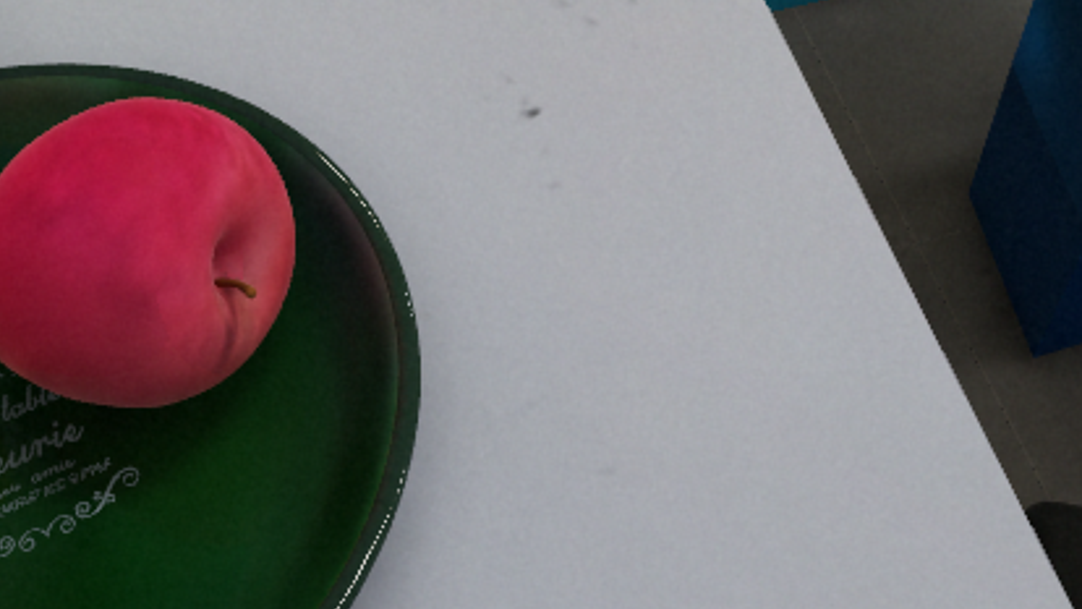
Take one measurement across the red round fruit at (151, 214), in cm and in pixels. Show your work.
Actual span ≈ 7.7 cm
Edge pixels: (62, 394), (205, 107)
Span in pixels = sqrt((205 - 62)^2 + (394 - 107)^2) = 321 px
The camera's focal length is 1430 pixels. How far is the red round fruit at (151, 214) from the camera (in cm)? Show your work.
Distance = focal length * actual span / span in pixels = 1430 * 7.7 / 321 = 34.3 cm
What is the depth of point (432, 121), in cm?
44.8
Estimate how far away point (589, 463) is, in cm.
37.6
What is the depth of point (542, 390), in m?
0.389
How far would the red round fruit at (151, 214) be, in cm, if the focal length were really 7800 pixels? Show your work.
Distance = focal length * actual span / span in pixels = 7800 * 7.7 / 321 = 187.1 cm
